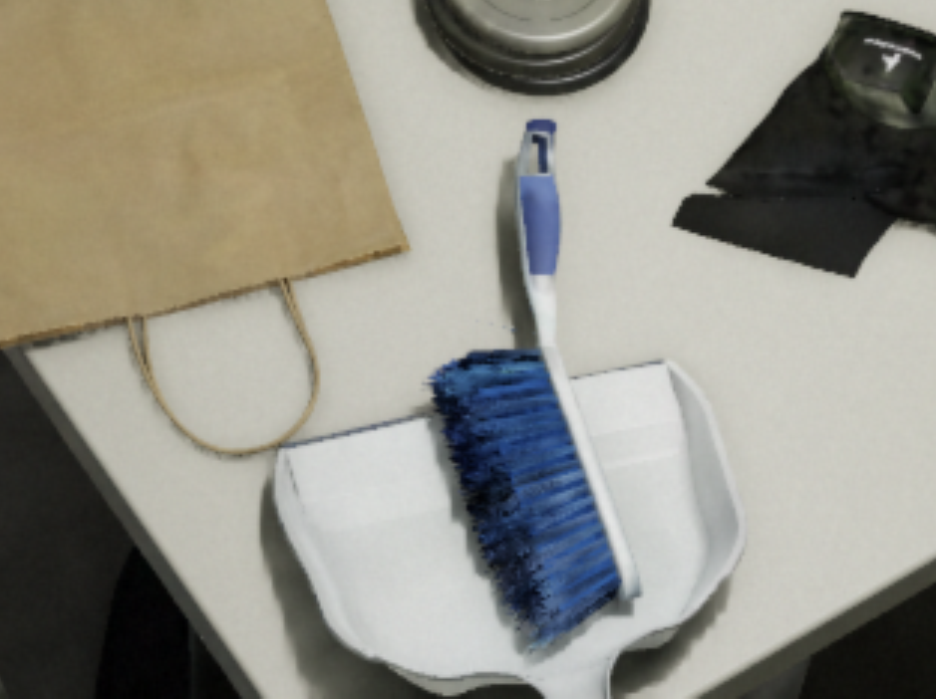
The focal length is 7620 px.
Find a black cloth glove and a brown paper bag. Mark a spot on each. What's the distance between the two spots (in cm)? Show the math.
Black cloth glove: pixel (883, 147), depth ≈ 447.6 cm
Brown paper bag: pixel (174, 34), depth ≈ 451.0 cm
Offset across the image ≈ 42.2 cm
Depth offset = 451.0 - 447.6 = 3.4 cm
Distance = √(offset across the image² + depth offset²) = √(42.2² + 3.4²) = 42.3 cm
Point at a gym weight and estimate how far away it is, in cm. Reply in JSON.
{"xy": [629, 49], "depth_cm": 451.0}
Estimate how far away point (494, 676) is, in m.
4.257
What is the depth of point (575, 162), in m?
4.485
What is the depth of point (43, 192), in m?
4.455
